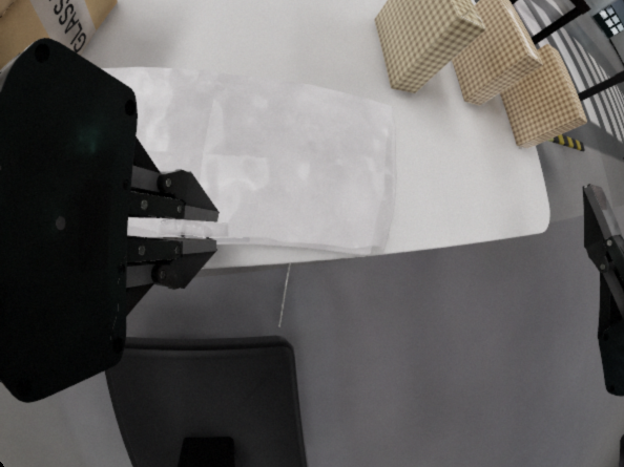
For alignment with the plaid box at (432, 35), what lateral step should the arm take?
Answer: I'd say 0.154 metres right.
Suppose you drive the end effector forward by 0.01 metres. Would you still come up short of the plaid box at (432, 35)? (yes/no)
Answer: Yes
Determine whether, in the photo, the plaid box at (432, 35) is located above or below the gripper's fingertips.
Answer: The plaid box at (432, 35) appears above the gripper's fingertips in the photo.
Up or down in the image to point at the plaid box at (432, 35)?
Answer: I'd say up.
